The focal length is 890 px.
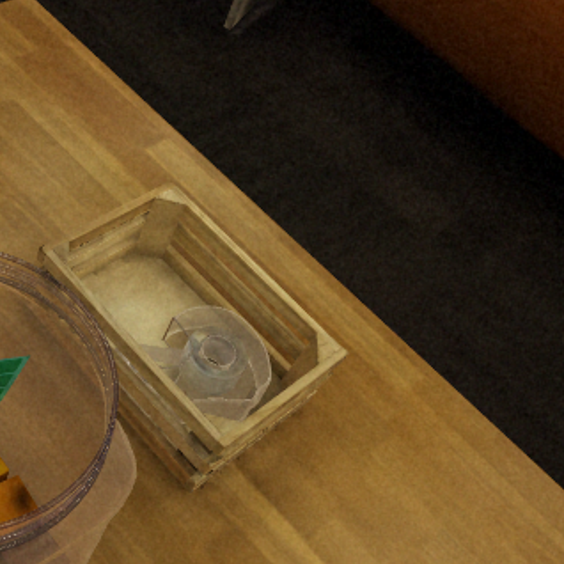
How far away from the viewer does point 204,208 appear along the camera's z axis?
2.163 ft

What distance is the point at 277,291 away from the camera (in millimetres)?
549

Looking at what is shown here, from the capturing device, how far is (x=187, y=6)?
210.8 centimetres

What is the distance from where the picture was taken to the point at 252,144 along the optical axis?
6.152ft

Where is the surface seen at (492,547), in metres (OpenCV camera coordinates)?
(0.124, 0.161, 0.566)

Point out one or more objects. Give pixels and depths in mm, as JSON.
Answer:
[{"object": "clear plastic jar", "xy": [36, 357], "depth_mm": 372}, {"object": "wooden box", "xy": [128, 311], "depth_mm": 570}]

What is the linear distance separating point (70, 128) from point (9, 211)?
0.335 feet

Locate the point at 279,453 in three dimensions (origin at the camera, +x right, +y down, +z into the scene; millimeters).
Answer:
(-3, 104, 550)

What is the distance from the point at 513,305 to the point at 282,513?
4.578ft

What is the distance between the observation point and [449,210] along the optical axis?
1966mm

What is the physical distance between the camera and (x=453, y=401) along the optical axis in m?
0.629

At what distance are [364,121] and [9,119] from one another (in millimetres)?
1486

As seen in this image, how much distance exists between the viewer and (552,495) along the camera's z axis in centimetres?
61.0

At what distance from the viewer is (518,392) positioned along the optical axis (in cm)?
170.1
